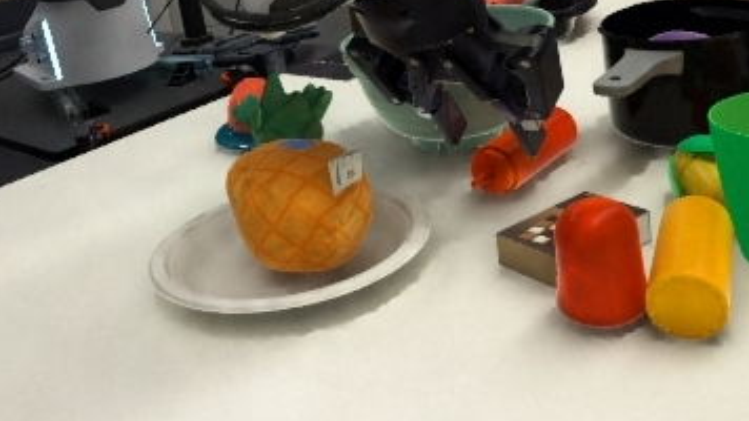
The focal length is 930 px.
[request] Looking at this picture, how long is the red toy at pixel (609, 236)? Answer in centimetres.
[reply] 6.3 cm
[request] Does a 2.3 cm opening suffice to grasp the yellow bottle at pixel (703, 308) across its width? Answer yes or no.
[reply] no
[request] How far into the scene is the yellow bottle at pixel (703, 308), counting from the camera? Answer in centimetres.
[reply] 42.5 cm
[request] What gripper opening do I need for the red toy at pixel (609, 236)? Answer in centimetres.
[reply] 4.0 cm
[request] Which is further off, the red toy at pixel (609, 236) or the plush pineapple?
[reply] the plush pineapple
